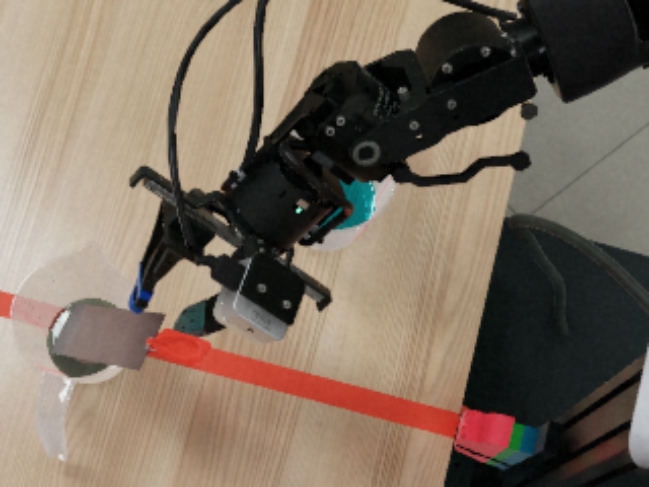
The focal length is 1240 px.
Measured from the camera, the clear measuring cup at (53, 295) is 94.2 cm away.
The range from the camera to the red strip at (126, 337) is 87.7 cm.
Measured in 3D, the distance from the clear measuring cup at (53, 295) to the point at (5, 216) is 9.7 cm.
